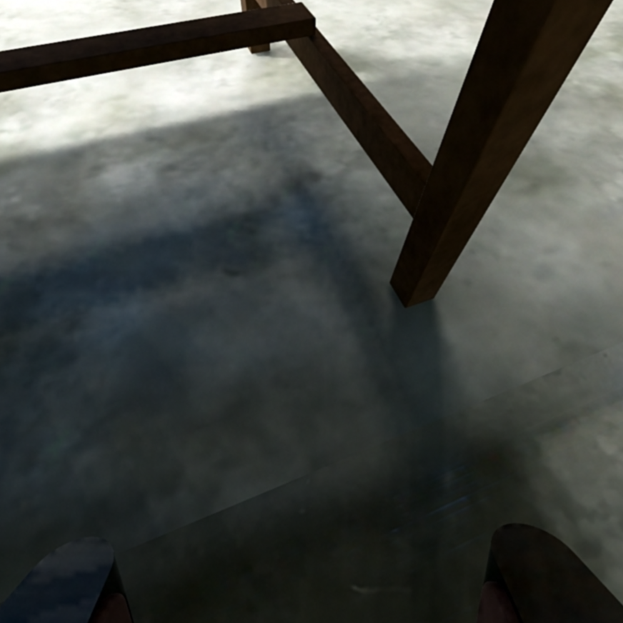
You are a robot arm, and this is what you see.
- Guess how far point x=561, y=482 is from the lens.
Options: 0.169 meters | 0.525 meters | 0.247 meters | 0.360 meters
- 0.525 meters
- Guess how far point x=220, y=46 is from the lens.
Options: 0.321 meters | 0.071 meters | 0.151 meters | 0.681 meters
- 0.681 meters
- Guess how far point x=170, y=546 is from the lens.
Options: 0.106 meters | 0.050 meters | 0.224 meters | 0.474 meters
- 0.474 meters
- Guess how far point x=232, y=158 is from the lens.
Options: 1.400 meters | 0.870 meters
- 0.870 meters
- Guess how far point x=246, y=1 is from the lens.
Options: 0.485 meters | 1.004 meters
- 1.004 meters
- Guess how far point x=573, y=387 is from the lens.
Options: 0.355 meters | 0.598 meters
- 0.598 meters
- Distance, point x=232, y=158 to point x=125, y=248?
Options: 0.238 meters | 0.341 meters
- 0.341 meters
